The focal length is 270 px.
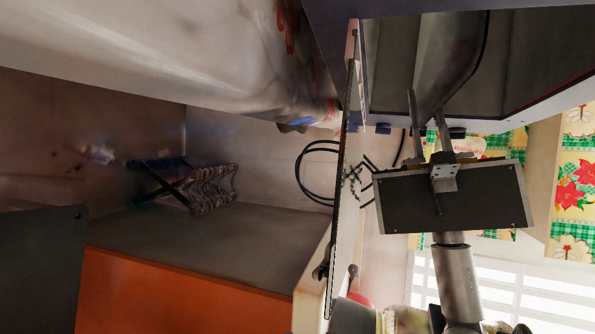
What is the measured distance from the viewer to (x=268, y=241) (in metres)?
0.720

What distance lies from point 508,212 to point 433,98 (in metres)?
0.154

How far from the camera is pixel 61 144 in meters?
0.693

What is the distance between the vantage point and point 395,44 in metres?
0.507

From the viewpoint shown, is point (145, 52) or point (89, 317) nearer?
point (145, 52)

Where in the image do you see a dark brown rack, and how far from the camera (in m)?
(220, 170), 0.971 m

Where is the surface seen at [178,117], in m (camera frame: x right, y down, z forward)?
(-0.517, -0.217, 1.112)

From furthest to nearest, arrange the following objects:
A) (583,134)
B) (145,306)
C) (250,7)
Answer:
1. (583,134)
2. (145,306)
3. (250,7)

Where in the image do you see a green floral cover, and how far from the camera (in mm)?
[591, 192], 729 mm

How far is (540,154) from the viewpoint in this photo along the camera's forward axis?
87.8cm

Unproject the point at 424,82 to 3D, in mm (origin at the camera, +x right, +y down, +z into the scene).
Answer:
(160, -108, 346)

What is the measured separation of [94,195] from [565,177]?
1325 mm

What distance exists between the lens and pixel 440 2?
18.9 centimetres

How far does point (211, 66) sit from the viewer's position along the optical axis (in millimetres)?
145

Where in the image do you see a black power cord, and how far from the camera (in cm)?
(298,177), 86.9 cm

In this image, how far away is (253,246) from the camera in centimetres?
68.5

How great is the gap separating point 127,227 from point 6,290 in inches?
14.77

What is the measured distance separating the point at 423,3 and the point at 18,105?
856mm

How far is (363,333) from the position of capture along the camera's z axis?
501mm

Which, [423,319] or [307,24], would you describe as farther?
[423,319]
